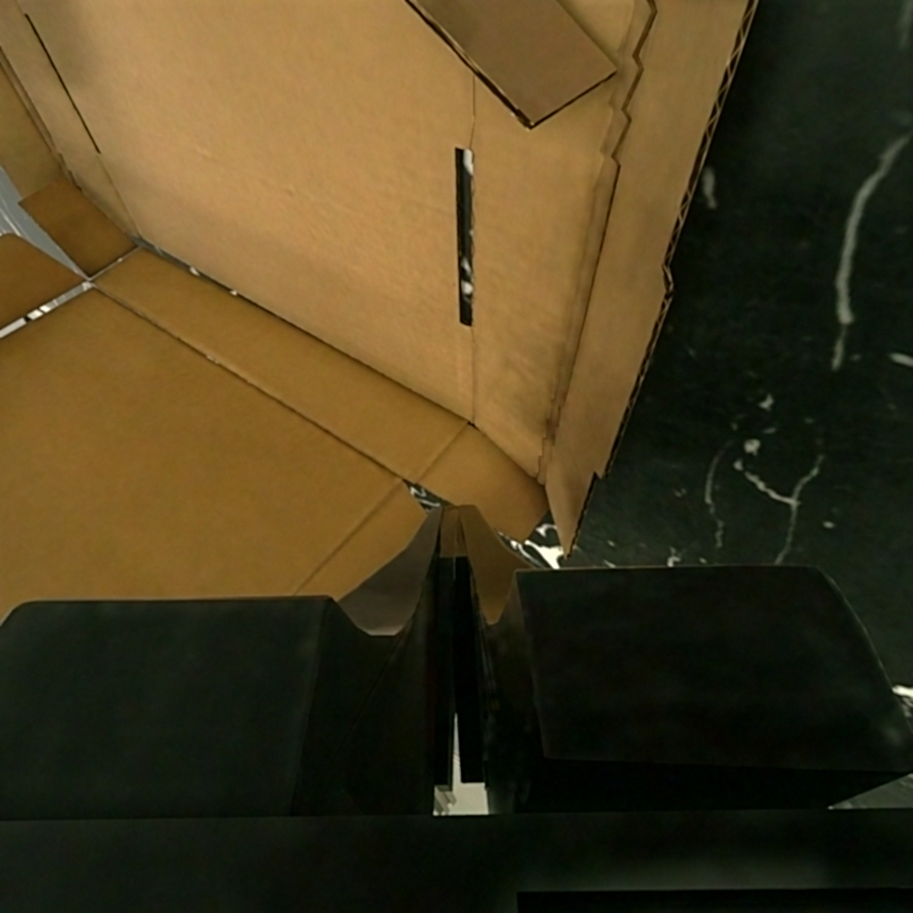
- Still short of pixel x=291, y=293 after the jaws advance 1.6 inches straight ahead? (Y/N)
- Y
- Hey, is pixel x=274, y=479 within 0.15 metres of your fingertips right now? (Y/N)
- Y
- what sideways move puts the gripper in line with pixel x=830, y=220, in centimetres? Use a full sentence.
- To be in line with pixel x=830, y=220, the fingertips should slide 6.2 centimetres to the right.
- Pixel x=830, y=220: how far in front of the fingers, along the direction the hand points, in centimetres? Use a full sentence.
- To be level with pixel x=830, y=220, the gripper must still advance 0.6 centimetres.
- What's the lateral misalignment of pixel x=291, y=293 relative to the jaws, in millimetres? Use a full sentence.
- Lining my fingers up with pixel x=291, y=293 takes a sideways move of 62 millimetres to the left.
